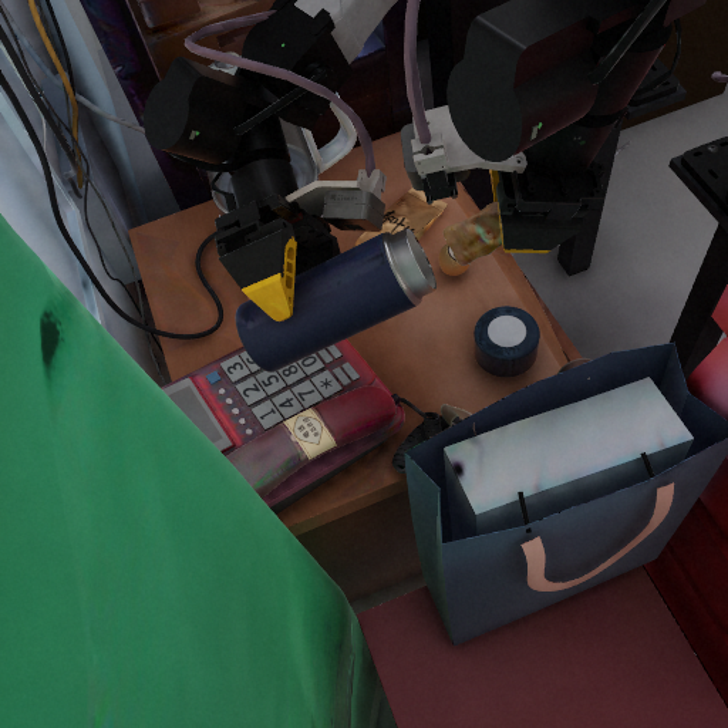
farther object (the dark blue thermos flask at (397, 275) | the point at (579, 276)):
The point at (579, 276)
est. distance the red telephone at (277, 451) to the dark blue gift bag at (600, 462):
27 cm
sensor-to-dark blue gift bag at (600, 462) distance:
58 cm
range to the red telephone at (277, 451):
65 cm
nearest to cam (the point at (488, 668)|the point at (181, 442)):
The point at (181, 442)
